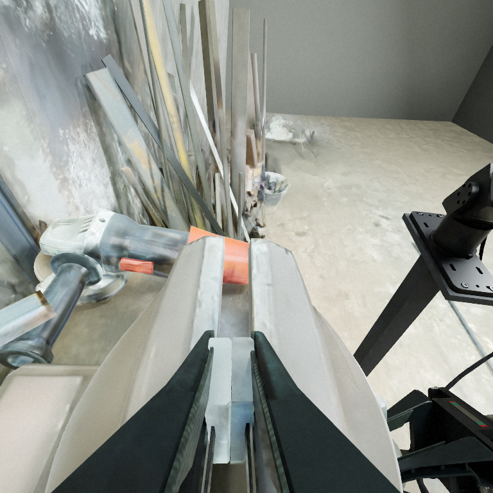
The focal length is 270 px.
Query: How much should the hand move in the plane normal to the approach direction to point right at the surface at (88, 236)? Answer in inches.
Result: 6.5 inches left, then 1.8 inches down.
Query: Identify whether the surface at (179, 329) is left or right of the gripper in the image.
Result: Left.
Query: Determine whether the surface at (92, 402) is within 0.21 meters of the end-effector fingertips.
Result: Yes.
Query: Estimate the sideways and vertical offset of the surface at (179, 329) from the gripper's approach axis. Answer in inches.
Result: 1.1 inches left, then 0.8 inches down.
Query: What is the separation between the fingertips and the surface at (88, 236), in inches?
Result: ~10.8 inches.
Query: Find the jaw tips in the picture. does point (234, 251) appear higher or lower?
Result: Higher.
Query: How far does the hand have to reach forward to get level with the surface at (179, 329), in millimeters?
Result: ~33 millimeters.
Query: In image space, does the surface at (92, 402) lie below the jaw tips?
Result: Yes.
